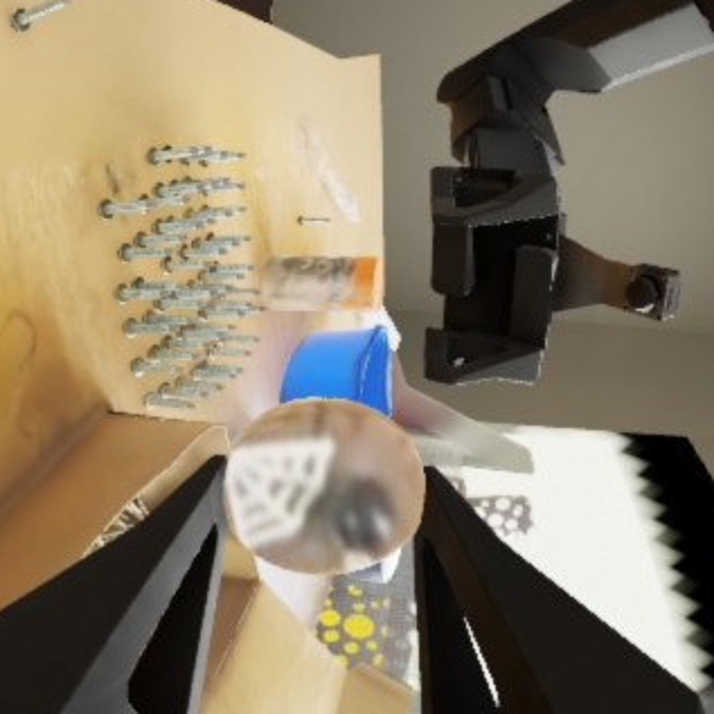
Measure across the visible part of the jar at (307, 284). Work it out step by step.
Real size ≈ 9.7 cm
Edges: (259, 284), (350, 284)
Apparent size = 350 − 259 = 91 px
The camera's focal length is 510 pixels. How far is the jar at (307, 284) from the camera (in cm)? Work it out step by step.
Distance = focal length × real size / apparent size = 510 × 9.7 / 91 = 54.4 cm
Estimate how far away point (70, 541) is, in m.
0.187
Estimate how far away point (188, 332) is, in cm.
38.8
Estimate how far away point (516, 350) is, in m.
0.253
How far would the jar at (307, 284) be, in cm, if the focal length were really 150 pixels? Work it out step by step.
Distance = focal length × real size / apparent size = 150 × 9.7 / 91 = 16.0 cm
